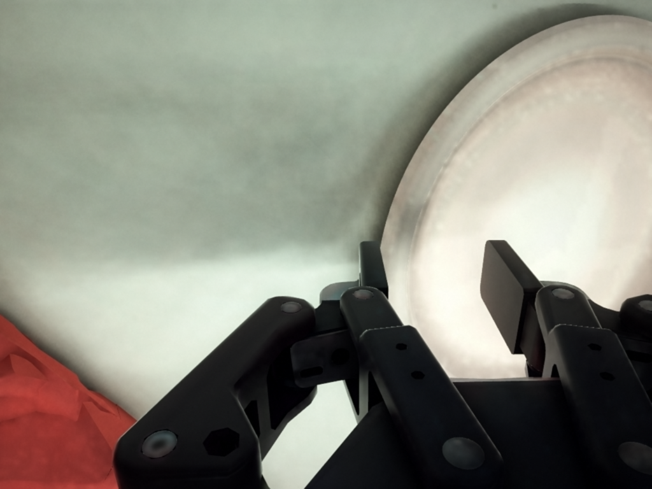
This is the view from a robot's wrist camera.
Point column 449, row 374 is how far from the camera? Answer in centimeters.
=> 21.0 cm.
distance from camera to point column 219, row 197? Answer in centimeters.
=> It's 16.0 cm away.
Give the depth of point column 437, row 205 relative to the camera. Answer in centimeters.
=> Estimated at 18.5 cm.
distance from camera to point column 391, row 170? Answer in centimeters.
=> Close to 17.8 cm.
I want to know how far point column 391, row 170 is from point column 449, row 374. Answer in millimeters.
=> About 94 mm apart.
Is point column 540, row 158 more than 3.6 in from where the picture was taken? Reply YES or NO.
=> YES
